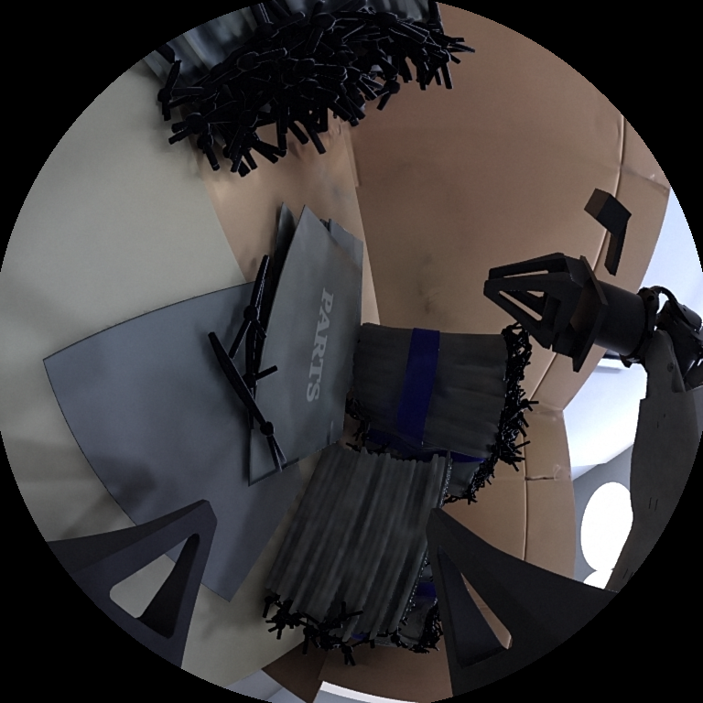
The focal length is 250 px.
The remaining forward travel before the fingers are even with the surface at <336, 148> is twenty-one centimetres.
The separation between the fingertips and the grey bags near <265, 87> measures seventeen centimetres.
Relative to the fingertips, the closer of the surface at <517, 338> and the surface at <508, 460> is the surface at <508, 460>.
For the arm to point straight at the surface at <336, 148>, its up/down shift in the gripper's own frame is twenty-eight centimetres up.
